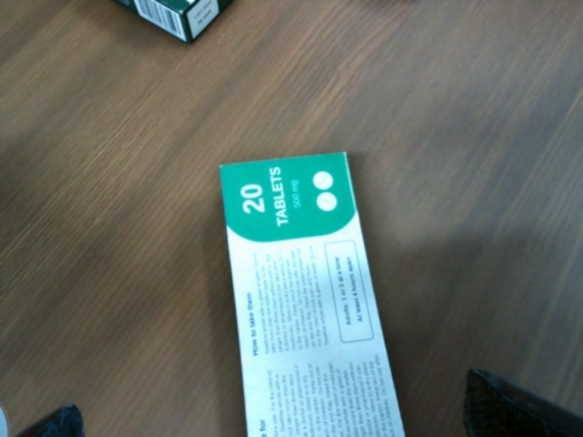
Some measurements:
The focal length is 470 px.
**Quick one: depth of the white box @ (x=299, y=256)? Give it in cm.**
17.1

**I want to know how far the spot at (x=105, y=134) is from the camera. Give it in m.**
0.214

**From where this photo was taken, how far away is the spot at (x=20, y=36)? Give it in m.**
0.233

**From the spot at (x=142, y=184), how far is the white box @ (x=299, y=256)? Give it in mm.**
82

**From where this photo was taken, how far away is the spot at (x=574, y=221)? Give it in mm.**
205

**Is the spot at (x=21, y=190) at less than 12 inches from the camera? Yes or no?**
Yes.

